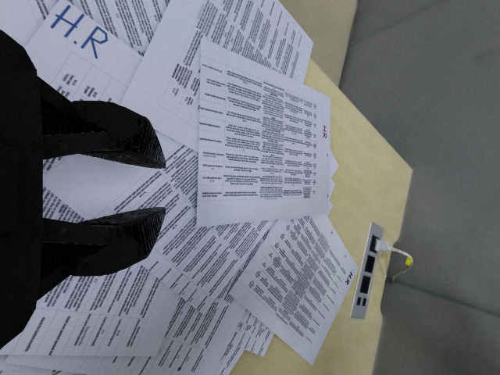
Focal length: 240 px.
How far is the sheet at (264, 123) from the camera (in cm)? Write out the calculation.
True size ≈ 20.7 cm
Edge pixels: (262, 221), (266, 67)
Size in the image = √((266 - 262)² + (221 - 67)²) = 154 px
Distance = focal length × true size / size in the image = 240 × 20.7 / 154 = 32.3 cm
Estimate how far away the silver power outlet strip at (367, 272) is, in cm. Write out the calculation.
True size ≈ 21.1 cm
Edge pixels: (357, 318), (378, 225)
Size in the image = √((378 - 357)² + (318 - 225)²) = 95 px
Distance = focal length × true size / size in the image = 240 × 21.1 / 95 = 53.3 cm
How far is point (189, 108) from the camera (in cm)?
25.6
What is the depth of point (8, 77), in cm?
6.0
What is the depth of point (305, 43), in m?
0.386
